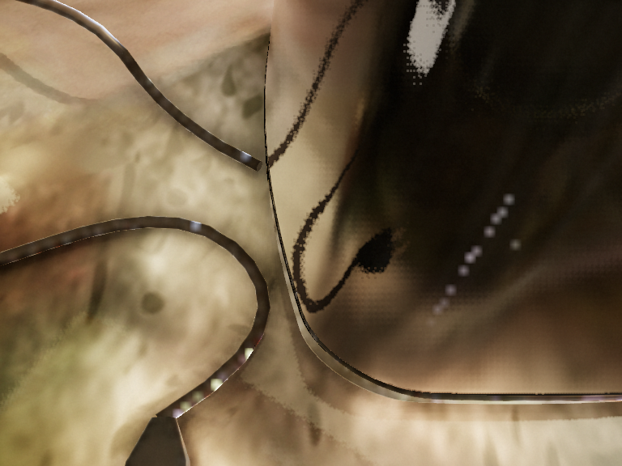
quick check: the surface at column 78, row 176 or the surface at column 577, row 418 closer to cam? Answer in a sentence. The nearer one is the surface at column 577, row 418.
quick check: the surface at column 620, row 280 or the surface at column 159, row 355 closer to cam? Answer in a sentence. The nearer one is the surface at column 620, row 280.
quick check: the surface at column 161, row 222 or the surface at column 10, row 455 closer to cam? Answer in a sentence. The nearer one is the surface at column 10, row 455.
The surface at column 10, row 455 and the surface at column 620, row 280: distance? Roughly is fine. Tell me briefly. Somewhere around 16cm.
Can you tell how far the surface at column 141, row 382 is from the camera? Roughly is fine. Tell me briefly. 15cm or so.
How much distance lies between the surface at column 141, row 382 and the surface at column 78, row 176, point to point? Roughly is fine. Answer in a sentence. The distance is about 8cm.
